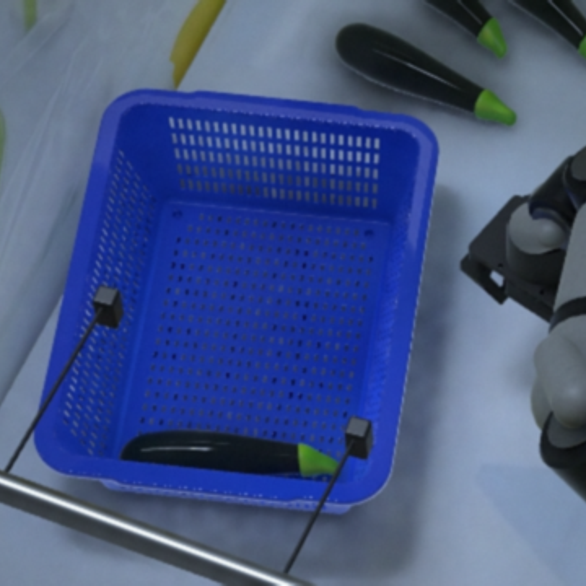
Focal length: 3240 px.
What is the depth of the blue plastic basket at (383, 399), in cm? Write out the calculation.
Actual size ~ 28.1 cm
Edges: (68, 273), (414, 324)
Apparent size = sqrt((414 - 68)**2 + (324 - 273)**2) = 350 px
Distance = focal length * actual size / apparent size = 3240 * 28.1 / 350 = 260.1 cm
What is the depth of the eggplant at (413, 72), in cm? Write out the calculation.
Actual size ~ 17.4 cm
Edges: (337, 34), (515, 123)
Apparent size = sqrt((515 - 337)**2 + (123 - 34)**2) = 199 px
Distance = focal length * actual size / apparent size = 3240 * 17.4 / 199 = 283.3 cm
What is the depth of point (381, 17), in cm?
285.4
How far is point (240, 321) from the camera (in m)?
2.69
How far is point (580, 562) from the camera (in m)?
2.58
